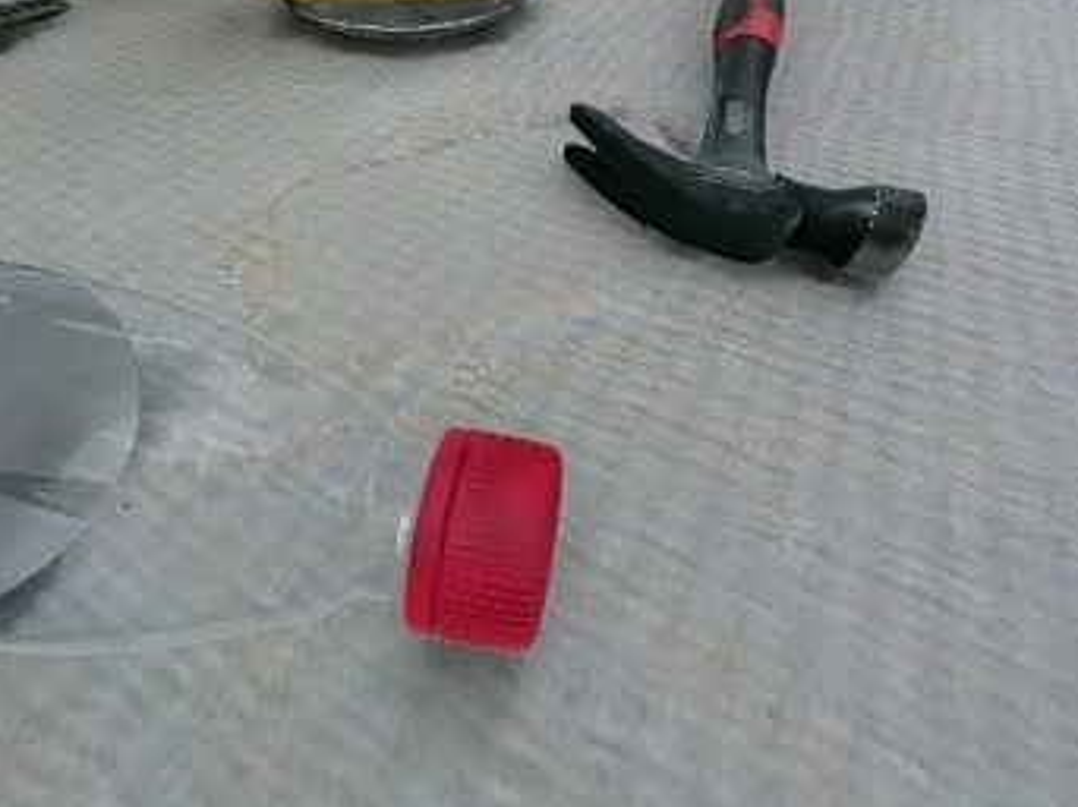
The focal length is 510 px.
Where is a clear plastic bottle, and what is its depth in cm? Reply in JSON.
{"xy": [74, 524], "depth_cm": 6.2}
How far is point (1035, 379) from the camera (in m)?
0.140
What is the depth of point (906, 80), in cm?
24.7
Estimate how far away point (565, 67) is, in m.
0.251
